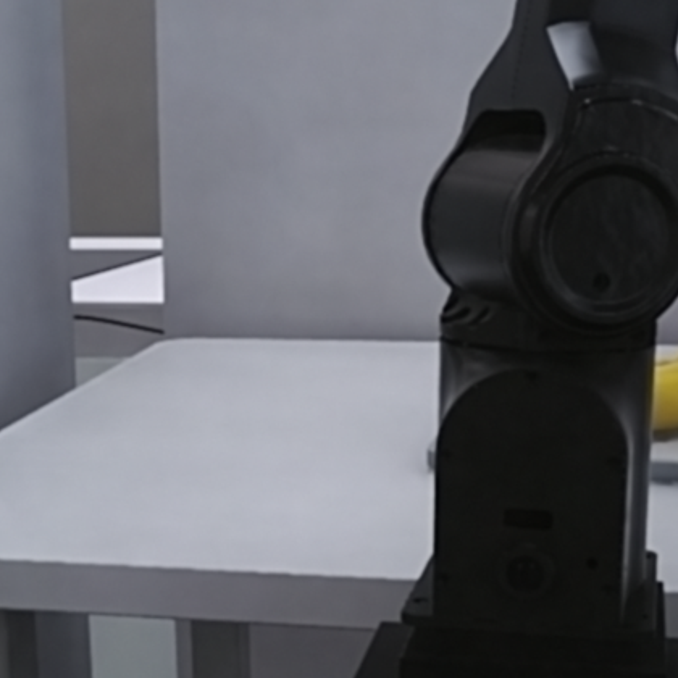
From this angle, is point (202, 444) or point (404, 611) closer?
point (404, 611)

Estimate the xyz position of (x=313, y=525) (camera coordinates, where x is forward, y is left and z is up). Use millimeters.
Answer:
(737, 12, -89)

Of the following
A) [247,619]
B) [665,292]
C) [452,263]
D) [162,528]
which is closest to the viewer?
[665,292]

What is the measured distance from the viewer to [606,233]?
0.479 m

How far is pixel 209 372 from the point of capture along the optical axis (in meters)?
1.130

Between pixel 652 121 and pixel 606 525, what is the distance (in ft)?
0.401

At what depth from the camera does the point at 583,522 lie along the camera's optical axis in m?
0.480

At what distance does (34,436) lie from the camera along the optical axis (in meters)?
0.931

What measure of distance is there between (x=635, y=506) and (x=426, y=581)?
0.075 metres

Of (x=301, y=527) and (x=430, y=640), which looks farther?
(x=301, y=527)

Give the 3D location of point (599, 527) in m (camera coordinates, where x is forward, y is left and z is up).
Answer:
(0.479, -0.080, -0.058)

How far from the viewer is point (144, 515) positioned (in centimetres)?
75.7

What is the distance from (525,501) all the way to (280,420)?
0.493 m

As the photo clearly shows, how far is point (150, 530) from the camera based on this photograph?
0.732 m

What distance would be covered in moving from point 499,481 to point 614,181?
0.097 m

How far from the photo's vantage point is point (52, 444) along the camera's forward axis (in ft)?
2.984

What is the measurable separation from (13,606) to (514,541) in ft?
0.972

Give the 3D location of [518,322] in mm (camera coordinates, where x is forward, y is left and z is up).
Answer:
(492, -56, 5)

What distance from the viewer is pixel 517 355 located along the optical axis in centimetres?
49.5

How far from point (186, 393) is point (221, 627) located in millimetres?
265

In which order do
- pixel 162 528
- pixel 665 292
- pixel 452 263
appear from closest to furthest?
pixel 665 292
pixel 452 263
pixel 162 528

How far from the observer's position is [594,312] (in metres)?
0.480
